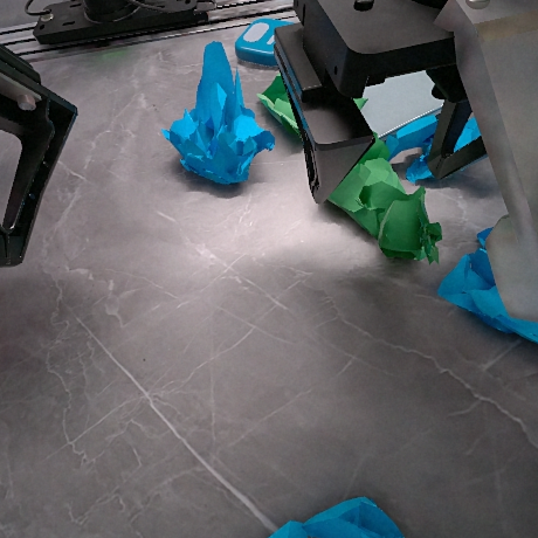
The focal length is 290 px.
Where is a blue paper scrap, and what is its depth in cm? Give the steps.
Location: (208, 128)
Edge pixels: (170, 142), (244, 103)
Apparent size = sqrt((244 - 170)^2 + (142 - 103)^2) = 84 px
Real size: about 6.7 cm
Distance = focal length * real size / apparent size = 290 * 6.7 / 84 = 23.1 cm
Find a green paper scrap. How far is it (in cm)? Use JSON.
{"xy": [380, 185], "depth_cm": 18.7}
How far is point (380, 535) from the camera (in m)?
0.127
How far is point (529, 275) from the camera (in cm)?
7.9
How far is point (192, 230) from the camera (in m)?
0.222
